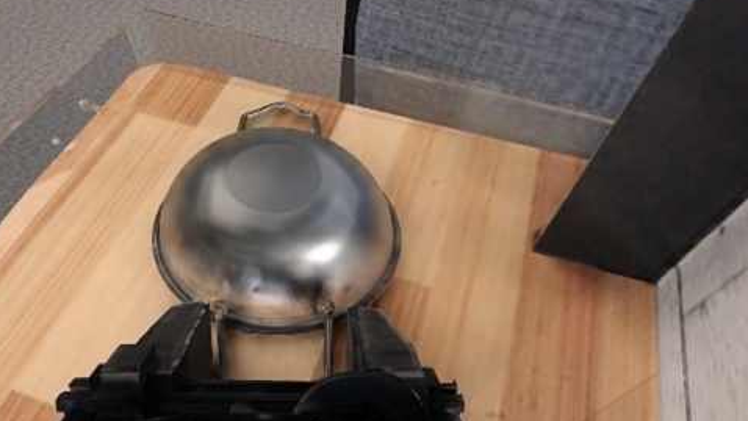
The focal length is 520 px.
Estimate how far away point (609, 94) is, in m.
0.23
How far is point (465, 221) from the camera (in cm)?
21.3
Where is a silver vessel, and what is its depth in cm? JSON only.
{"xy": [263, 229], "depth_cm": 17.2}
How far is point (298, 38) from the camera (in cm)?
130.9
